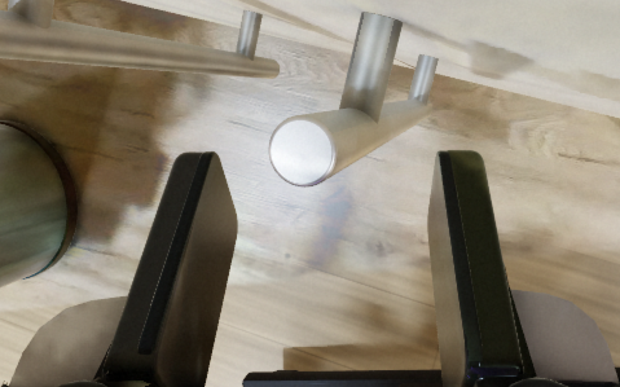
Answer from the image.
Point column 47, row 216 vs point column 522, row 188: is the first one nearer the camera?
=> No
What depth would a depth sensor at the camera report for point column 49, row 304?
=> 1.053 metres
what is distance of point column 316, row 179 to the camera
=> 0.080 metres
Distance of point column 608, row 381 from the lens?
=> 0.059 metres
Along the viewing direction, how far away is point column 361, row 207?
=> 0.819 metres
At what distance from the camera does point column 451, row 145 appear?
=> 0.754 metres
